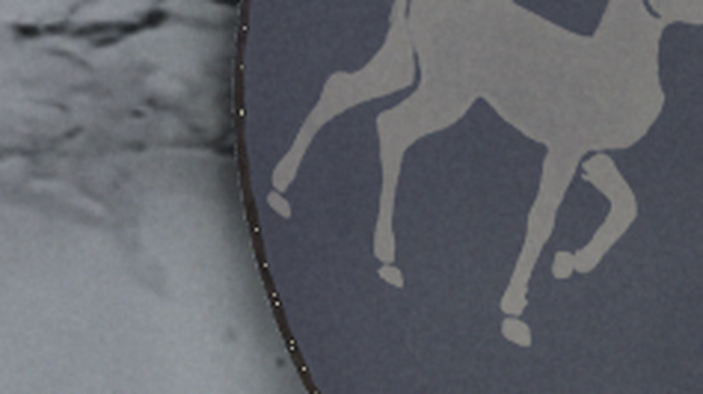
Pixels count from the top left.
camera to the spot at pixel (10, 359) distance pls
Use mm. Tell me briefly. -> Roughly 179 millimetres.
camera to the spot at pixel (520, 356) distance pls
Use mm. Tell me briefly. -> Roughly 207 millimetres.
camera to the spot at pixel (443, 191) distance pls
Use mm. Tell me briefly. -> Roughly 204 millimetres.
camera to the spot at pixel (458, 34) distance pls
Use mm. Tell me briefly. -> Roughly 210 millimetres.
